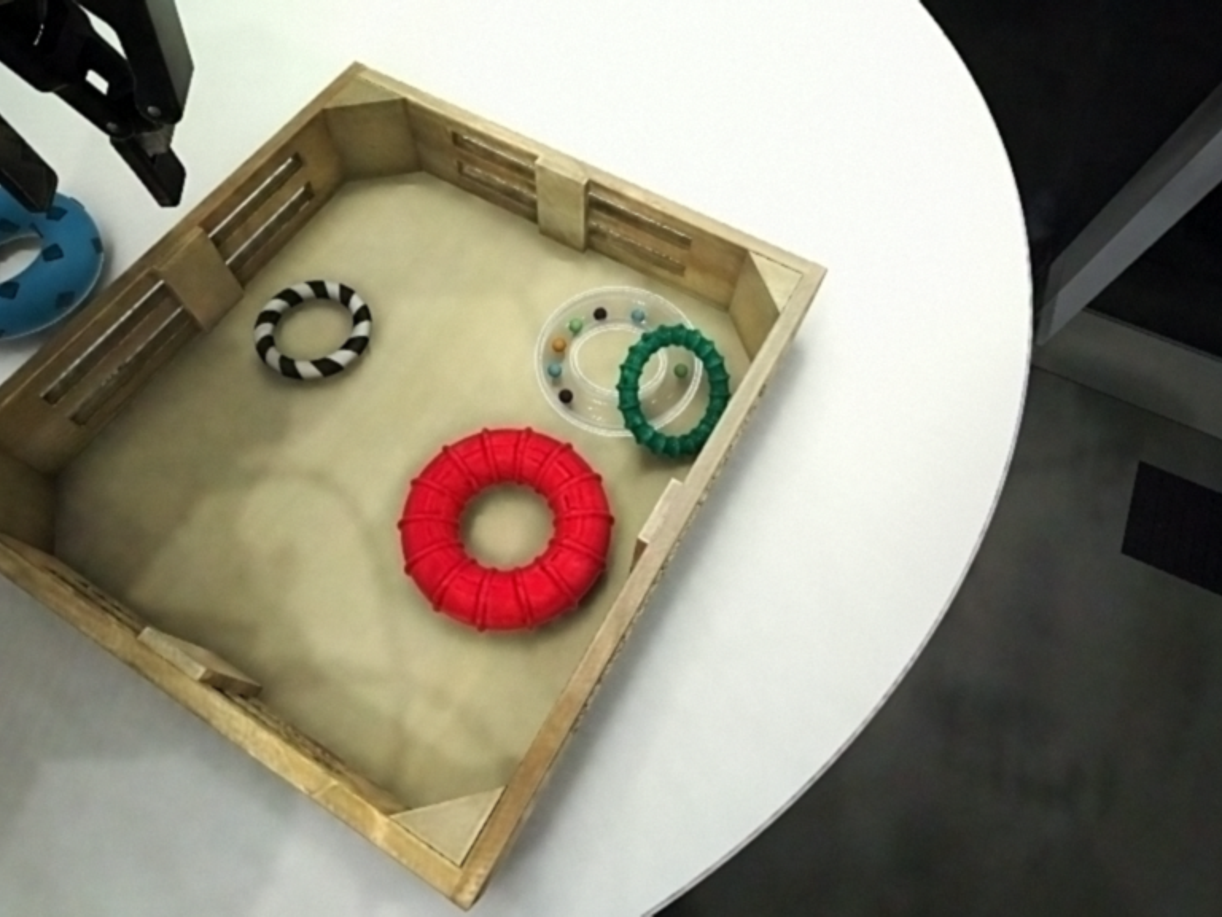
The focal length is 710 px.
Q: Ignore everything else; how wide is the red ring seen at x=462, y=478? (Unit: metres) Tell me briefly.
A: Something like 0.09 m.
